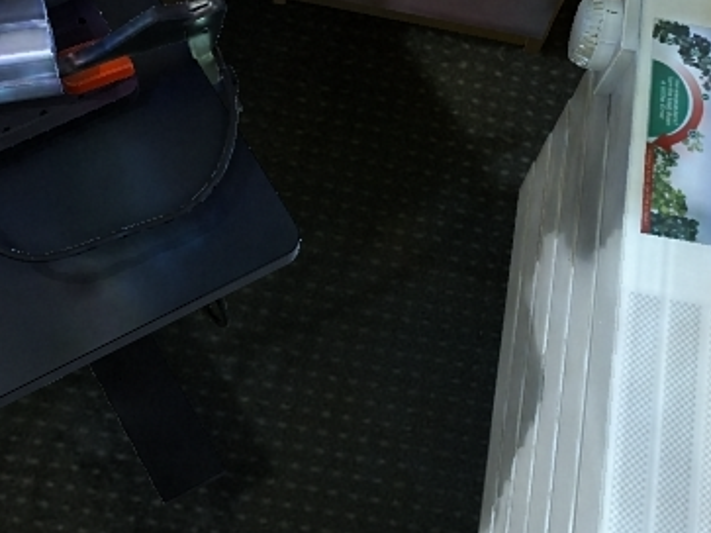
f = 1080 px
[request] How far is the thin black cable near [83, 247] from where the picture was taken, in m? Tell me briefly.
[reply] Looking through the camera, the thin black cable near [83, 247] is about 0.64 meters away.
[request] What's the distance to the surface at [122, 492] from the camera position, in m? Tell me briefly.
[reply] In this image, the depth of the surface at [122, 492] is roughly 1.34 meters.
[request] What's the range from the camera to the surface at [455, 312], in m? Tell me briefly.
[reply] The depth of the surface at [455, 312] is 1.48 meters.
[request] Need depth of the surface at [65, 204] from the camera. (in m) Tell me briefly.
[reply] The surface at [65, 204] sits 0.68 meters from the camera.
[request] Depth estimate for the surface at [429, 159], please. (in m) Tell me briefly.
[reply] The camera sees the surface at [429, 159] at a depth of 1.56 meters.
